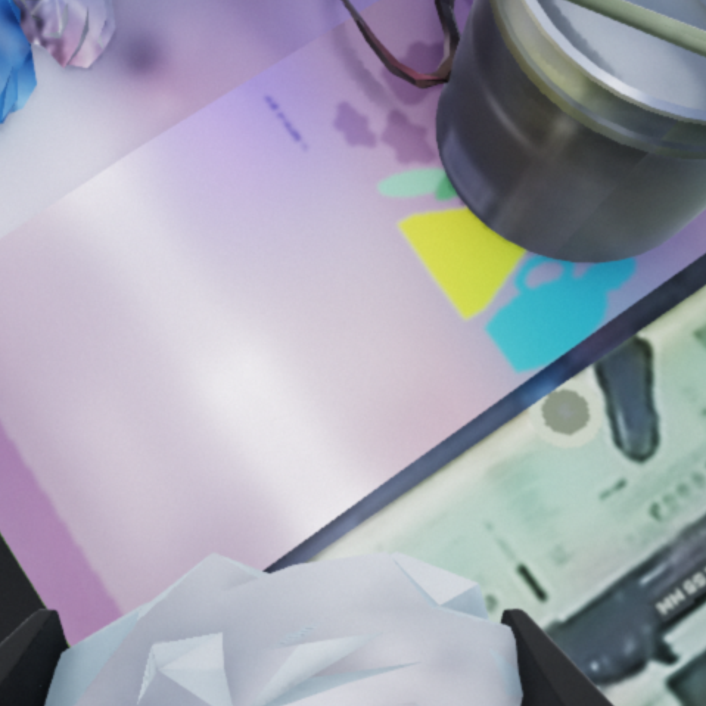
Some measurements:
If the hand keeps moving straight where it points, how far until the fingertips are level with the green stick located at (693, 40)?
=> 19.2 cm.
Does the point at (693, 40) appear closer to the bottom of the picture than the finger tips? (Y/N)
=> N.
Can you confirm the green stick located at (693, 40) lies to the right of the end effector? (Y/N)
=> Y.
